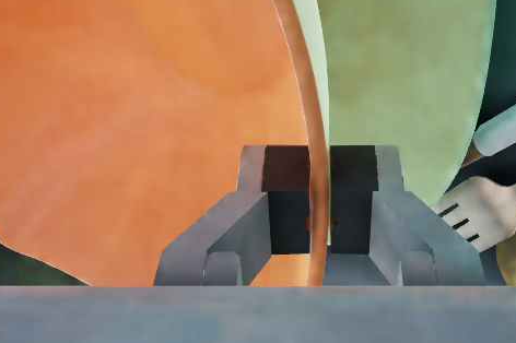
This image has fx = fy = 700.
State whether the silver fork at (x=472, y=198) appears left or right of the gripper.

Pretty sure it's right.

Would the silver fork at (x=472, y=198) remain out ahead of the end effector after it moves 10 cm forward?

No

